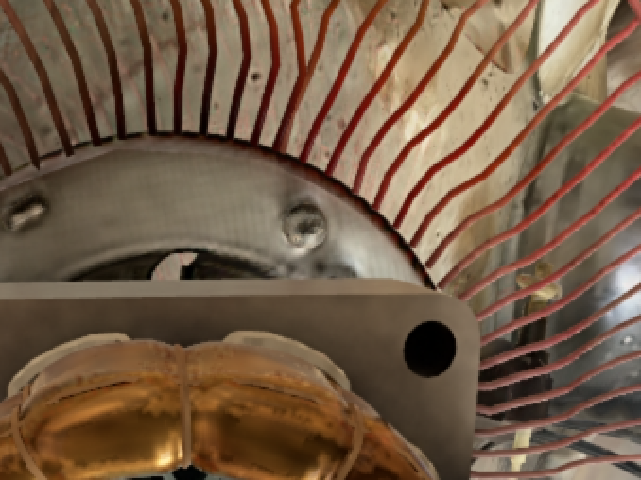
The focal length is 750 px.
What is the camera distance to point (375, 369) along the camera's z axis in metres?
0.073

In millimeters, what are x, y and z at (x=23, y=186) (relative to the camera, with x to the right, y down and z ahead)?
(-38, -8, 92)

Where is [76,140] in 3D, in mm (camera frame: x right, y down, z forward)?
(-48, -21, 144)

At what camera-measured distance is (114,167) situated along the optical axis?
0.317 feet

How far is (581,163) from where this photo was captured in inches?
12.89

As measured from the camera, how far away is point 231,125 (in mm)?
105

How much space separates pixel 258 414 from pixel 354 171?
17.8 centimetres

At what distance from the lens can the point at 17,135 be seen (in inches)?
5.20

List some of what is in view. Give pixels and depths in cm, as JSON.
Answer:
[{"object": "red wire fan guard", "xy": [258, 189], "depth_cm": 10.5}, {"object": "copper coil motor stator", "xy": [320, 426], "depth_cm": 5.3}]

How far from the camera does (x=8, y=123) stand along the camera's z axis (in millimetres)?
130

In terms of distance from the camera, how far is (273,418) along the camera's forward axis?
5.2 centimetres

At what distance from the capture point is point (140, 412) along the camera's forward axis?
50 millimetres

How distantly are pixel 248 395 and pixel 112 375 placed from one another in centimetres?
1.0
